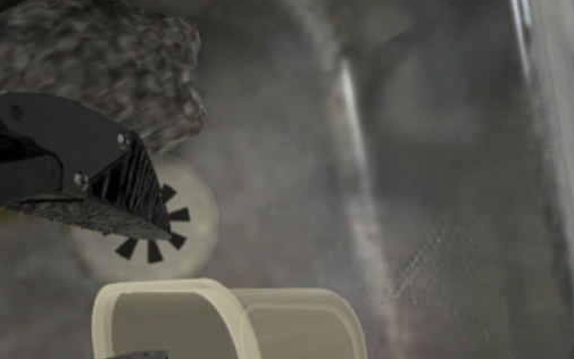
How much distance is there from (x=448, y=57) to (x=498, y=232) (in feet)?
0.33

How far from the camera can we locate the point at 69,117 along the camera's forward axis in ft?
0.43

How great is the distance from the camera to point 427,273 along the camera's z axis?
302 millimetres

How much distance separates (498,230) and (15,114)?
228 millimetres

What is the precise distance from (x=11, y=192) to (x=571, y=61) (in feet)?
0.84

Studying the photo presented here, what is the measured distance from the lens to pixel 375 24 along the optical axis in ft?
1.05

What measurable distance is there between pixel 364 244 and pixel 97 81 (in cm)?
18.8

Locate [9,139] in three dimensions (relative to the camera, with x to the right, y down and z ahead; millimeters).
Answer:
(-58, -8, 117)

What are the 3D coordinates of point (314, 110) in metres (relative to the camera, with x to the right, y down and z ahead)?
(0.020, -0.044, 0.337)

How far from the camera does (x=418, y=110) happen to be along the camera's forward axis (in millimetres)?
298

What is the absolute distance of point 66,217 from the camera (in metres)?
0.15

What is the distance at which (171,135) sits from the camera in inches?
9.94

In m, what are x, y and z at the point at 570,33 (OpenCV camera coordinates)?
(0.148, -0.075, 0.254)

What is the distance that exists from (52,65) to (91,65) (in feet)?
0.05

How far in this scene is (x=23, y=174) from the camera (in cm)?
11.3

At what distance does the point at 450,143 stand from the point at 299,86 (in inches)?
4.26

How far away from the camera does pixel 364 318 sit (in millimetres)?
327

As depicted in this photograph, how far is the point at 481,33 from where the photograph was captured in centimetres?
25.9
